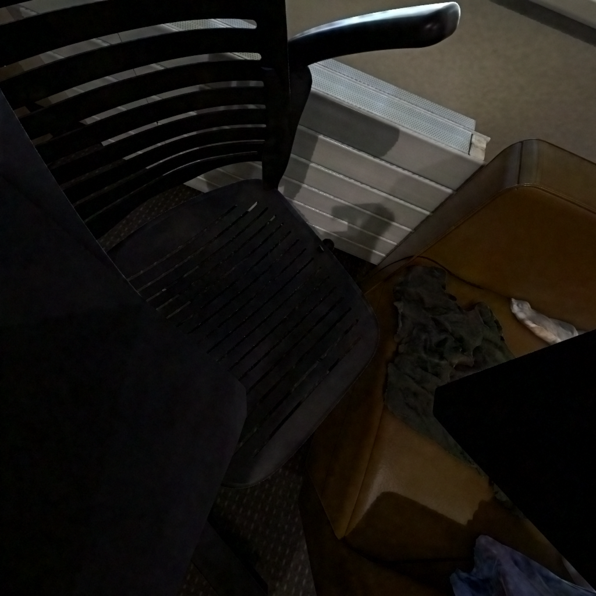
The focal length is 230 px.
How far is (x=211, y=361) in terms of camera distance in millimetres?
56

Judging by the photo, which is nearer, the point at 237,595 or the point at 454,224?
the point at 454,224

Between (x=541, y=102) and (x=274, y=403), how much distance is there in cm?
73.7

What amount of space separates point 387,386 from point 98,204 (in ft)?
1.82

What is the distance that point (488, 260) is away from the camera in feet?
1.48

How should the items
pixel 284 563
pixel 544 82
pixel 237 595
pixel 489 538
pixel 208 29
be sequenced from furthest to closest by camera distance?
1. pixel 284 563
2. pixel 237 595
3. pixel 544 82
4. pixel 489 538
5. pixel 208 29

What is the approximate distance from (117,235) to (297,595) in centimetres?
135.0

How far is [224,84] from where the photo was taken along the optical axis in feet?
1.57

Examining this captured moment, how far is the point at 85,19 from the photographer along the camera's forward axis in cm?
21.9

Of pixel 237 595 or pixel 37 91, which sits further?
pixel 237 595

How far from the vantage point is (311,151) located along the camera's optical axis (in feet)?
1.78

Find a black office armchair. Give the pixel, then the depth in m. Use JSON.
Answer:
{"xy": [178, 224], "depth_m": 0.460}

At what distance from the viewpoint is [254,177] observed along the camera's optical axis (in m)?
0.68

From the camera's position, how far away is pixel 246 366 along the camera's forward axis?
0.41 meters

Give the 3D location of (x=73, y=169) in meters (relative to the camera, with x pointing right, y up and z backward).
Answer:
(-0.280, 0.160, -0.285)

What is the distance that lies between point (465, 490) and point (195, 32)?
735mm

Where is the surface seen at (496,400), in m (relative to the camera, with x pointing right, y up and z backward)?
(0.054, -0.028, -0.063)

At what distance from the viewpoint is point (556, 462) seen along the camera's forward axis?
0.05 metres
